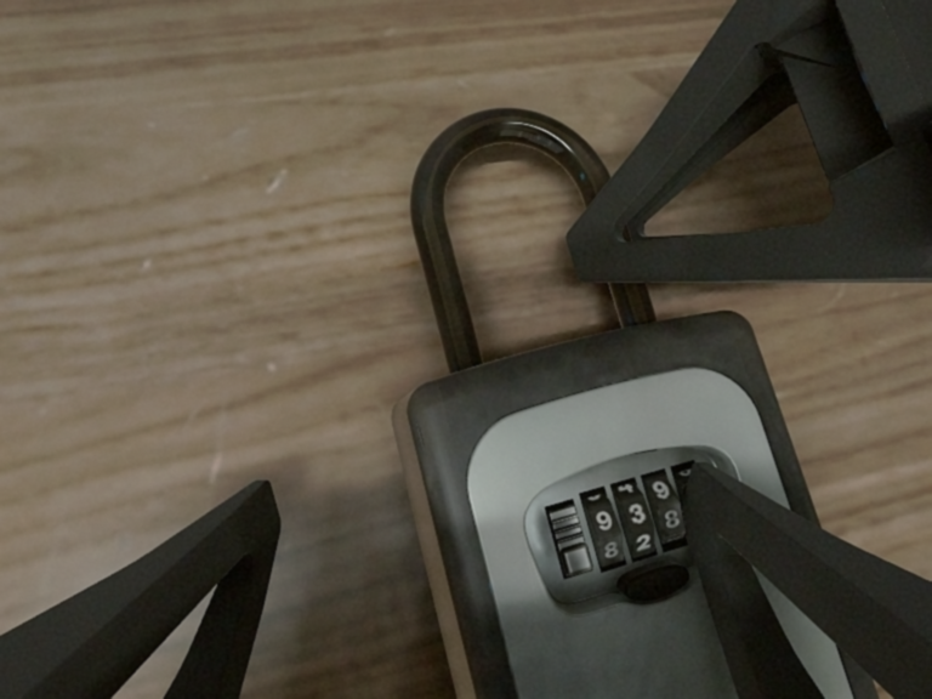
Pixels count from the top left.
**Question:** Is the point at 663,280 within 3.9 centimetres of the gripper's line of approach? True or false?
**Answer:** false

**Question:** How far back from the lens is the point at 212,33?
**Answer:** 16.2 centimetres

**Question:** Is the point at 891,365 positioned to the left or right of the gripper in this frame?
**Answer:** right

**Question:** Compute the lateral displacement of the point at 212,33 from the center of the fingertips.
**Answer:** 8.1 centimetres left

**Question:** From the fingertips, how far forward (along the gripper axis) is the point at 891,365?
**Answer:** 6.3 centimetres

